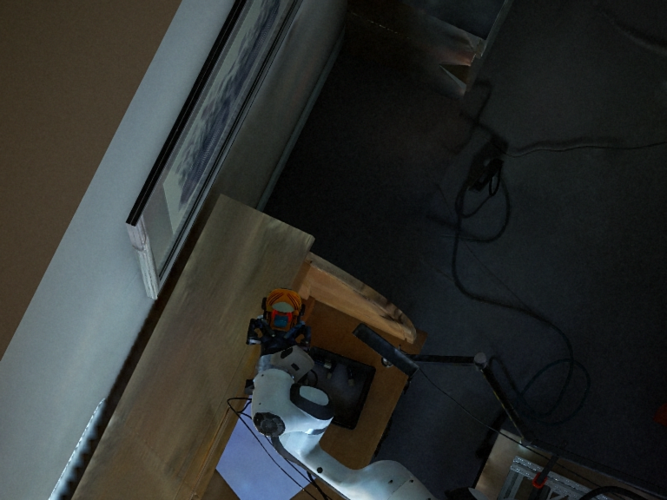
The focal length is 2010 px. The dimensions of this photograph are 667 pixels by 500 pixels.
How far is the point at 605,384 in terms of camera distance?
5763mm

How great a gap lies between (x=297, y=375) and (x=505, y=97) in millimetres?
1853

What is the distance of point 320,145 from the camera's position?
588.4 centimetres

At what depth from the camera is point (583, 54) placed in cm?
596.6

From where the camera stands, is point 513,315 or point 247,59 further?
point 513,315

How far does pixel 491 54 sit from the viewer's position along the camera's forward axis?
19.547 ft

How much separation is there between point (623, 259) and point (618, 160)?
299mm

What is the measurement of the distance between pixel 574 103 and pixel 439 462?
113.5cm

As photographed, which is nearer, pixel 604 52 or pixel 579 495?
pixel 579 495

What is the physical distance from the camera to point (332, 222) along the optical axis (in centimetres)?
583.7

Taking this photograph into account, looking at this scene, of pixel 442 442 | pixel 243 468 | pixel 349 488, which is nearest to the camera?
pixel 349 488

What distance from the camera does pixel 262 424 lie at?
4.231m

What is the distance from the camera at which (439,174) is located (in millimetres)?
5877

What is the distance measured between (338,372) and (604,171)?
4.351 feet

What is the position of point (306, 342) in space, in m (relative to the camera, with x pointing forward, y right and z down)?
(4.410, -0.060, 0.202)

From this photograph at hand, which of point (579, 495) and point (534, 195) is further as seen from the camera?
point (534, 195)

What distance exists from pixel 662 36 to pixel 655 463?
1271 mm

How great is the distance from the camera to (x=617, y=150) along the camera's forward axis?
19.383ft

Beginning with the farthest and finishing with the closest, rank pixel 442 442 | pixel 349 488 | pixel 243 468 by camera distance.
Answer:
pixel 442 442 → pixel 243 468 → pixel 349 488

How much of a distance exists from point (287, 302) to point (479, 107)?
1.632 m

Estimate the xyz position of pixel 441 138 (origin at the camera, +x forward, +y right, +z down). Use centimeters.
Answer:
(590.0, 31.7, -32.7)

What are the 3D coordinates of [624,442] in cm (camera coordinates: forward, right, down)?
(573.0, 82.9, 54.7)

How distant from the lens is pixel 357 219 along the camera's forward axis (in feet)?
19.166
